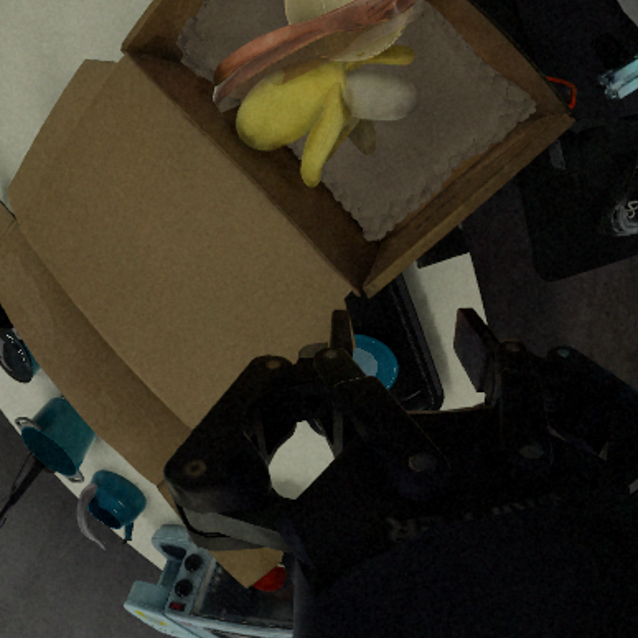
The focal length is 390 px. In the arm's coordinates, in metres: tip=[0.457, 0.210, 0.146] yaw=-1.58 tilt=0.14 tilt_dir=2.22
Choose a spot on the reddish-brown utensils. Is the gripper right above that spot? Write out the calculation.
Reddish-brown utensils: pixel (279, 48)
Going straight down, the gripper lands at: (396, 267)
Error right in the image ≈ -0.073 m
Error up in the image ≈ 0.133 m
Image right, in the arm's axes = (cos(yaw), sin(yaw)) = (cos(-1.58), sin(-1.58)) = (-0.009, -1.000)
Image up, in the arm's axes = (-sin(yaw), cos(yaw)) = (1.000, -0.009)
Move = error right × image right + error up × image up = -0.073 × (-0.009, -1.000) + 0.133 × (1.000, -0.009) = (0.134, 0.072) m
Goal = tip + move = (0.457, 0.210) + (0.134, 0.072) = (0.591, 0.282) m
Distance to move = √(0.134² + 0.072²) = 0.152 m
Lined up (within 0.02 m)? 0.152 ≥ 0.02, so no
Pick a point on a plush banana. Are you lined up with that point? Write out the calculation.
Plush banana: pixel (299, 103)
Going straight down, the gripper lands at: (396, 267)
Error right in the image ≈ -0.060 m
Error up in the image ≈ 0.097 m
Image right, in the arm's axes = (cos(yaw), sin(yaw)) = (cos(-1.58), sin(-1.58)) = (-0.009, -1.000)
Image up, in the arm's axes = (-sin(yaw), cos(yaw)) = (1.000, -0.009)
Move = error right × image right + error up × image up = -0.060 × (-0.009, -1.000) + 0.097 × (1.000, -0.009) = (0.098, 0.059) m
Goal = tip + move = (0.457, 0.210) + (0.098, 0.059) = (0.555, 0.269) m
Distance to move = √(0.098² + 0.059²) = 0.114 m
Lined up (within 0.02 m)? 0.114 ≥ 0.02, so no
